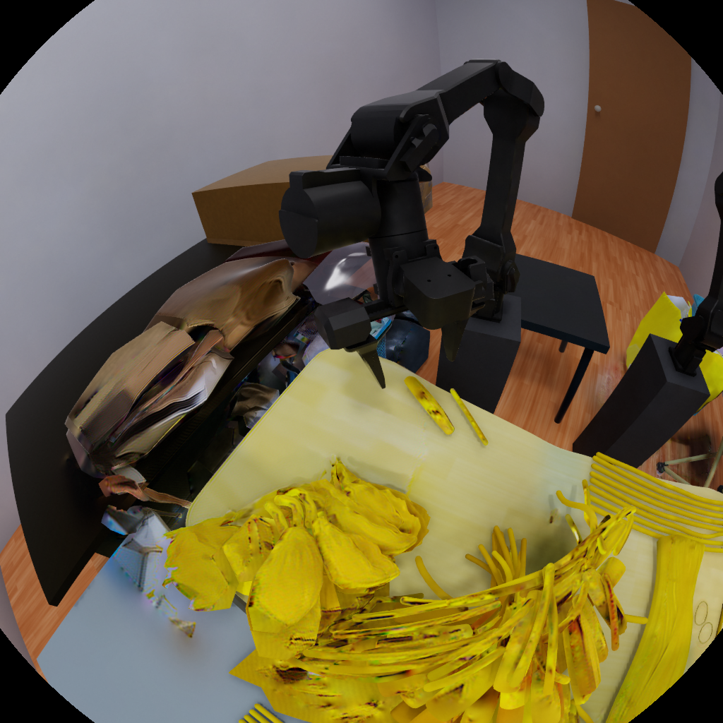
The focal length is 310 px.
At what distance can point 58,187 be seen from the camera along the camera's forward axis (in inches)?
20.30

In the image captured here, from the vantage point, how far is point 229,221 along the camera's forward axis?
0.714 metres

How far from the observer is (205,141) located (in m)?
0.874

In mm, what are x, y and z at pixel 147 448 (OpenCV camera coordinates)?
(-279, 114, 326)

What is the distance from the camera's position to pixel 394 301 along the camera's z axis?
0.878ft

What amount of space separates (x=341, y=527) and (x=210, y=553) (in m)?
0.168

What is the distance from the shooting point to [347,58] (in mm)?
1122

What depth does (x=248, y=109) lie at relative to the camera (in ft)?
3.042

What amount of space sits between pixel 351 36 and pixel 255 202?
1510 millimetres

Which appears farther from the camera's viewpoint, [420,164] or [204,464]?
[204,464]

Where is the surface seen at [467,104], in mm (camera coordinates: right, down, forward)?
(105, -255, 221)

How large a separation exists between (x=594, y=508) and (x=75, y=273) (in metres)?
1.390

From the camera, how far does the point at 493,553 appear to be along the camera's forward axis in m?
0.249

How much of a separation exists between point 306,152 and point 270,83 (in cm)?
41.2

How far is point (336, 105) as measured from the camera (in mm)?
1258

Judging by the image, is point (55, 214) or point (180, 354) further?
point (55, 214)

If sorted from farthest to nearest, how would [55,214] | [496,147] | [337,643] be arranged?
1. [55,214]
2. [496,147]
3. [337,643]
